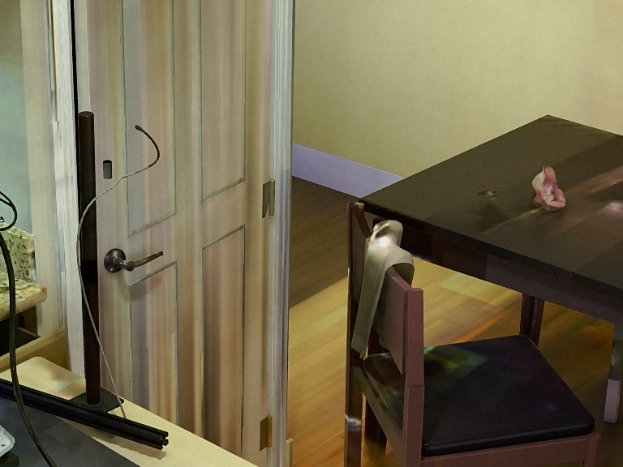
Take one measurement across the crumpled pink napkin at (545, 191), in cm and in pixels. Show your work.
Real size ≈ 9.9 cm
Endpoints: (538, 174), (554, 210)
Size in pixels = √((554 - 538)² + (210 - 174)²) = 39 px
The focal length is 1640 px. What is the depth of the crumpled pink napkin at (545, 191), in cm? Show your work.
Distance from the camera = focal length × real size / size in pixels = 1640 × 9.9 / 39 = 416.3 cm
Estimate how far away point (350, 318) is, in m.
3.827
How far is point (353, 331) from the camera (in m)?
3.836
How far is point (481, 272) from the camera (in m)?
4.008
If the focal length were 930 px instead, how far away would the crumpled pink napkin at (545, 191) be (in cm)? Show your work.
Distance from the camera = focal length × real size / size in pixels = 930 × 9.9 / 39 = 236.1 cm
